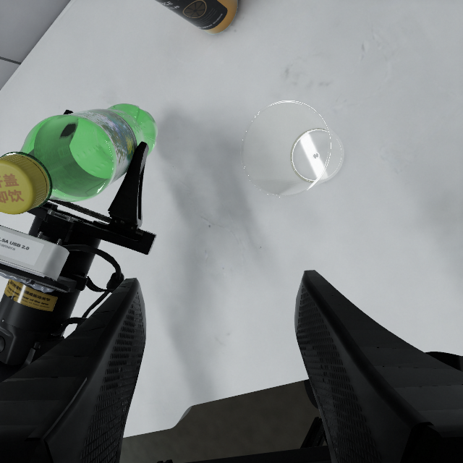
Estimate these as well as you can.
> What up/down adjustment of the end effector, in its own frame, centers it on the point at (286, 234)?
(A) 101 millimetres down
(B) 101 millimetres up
A
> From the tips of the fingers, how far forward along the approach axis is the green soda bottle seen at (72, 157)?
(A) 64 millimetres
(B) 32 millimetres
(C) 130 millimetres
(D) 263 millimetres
C
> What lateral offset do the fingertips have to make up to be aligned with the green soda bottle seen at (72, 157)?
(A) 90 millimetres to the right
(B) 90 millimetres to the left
B
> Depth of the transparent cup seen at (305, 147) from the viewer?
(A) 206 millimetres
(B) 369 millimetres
B
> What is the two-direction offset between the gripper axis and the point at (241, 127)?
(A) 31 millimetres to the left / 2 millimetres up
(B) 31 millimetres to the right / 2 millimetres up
B
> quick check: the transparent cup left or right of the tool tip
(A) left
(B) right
B
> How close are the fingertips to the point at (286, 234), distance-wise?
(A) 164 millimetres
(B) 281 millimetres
B
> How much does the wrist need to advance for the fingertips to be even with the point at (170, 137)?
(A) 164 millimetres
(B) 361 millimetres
B
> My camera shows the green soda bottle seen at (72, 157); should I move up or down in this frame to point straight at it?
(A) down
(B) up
B
